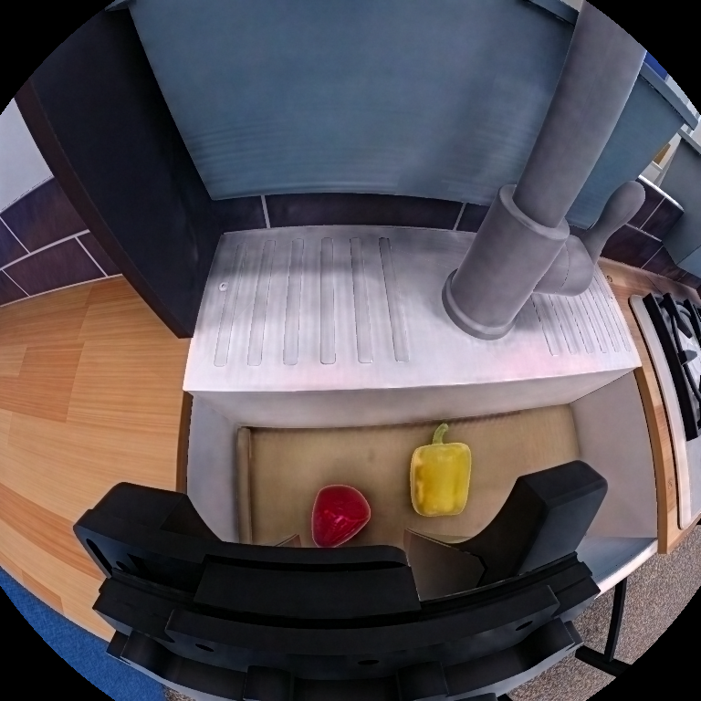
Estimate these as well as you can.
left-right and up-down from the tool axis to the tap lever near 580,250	right by 0.12 m, up by 0.15 m
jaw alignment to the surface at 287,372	left by 0.03 m, up by 0.09 m
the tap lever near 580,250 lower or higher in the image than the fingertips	higher
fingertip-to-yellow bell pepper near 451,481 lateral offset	right by 0.07 m
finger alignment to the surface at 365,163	right by 0.01 m, up by 0.18 m
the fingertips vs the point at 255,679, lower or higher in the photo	higher
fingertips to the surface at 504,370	right by 0.08 m, up by 0.09 m, forward by 0.03 m
